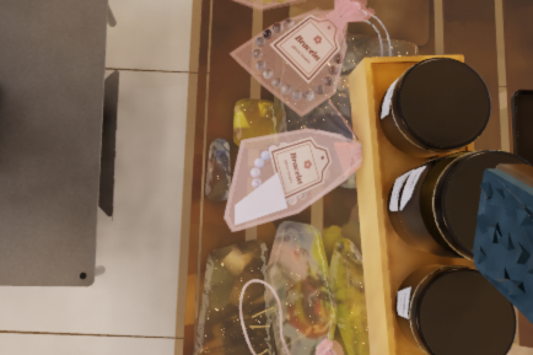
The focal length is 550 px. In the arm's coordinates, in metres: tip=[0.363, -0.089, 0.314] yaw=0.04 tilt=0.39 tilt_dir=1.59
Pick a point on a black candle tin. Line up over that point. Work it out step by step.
Black candle tin: pixel (398, 143)
Going straight down, the gripper lands at: (211, 229)
Error right in the picture ≈ 0.139 m
Error up in the picture ≈ 0.063 m
Picture right, in the arm's axes = (cos(yaw), sin(yaw)) = (cos(0.04), sin(0.04)) = (0.999, 0.040)
Picture up, in the arm's axes = (-sin(yaw), cos(yaw)) = (-0.040, 0.999)
Move = error right * picture right + error up * picture up = 0.139 * (0.999, 0.040) + 0.063 * (-0.040, 0.999) = (0.136, 0.068) m
New position = tip + move = (0.363, -0.089) + (0.136, 0.068) = (0.499, -0.021) m
Length of the move = sqrt(0.136^2 + 0.068^2) = 0.152 m
Lined up already (within 0.02 m)? 0.152 >= 0.02, so no
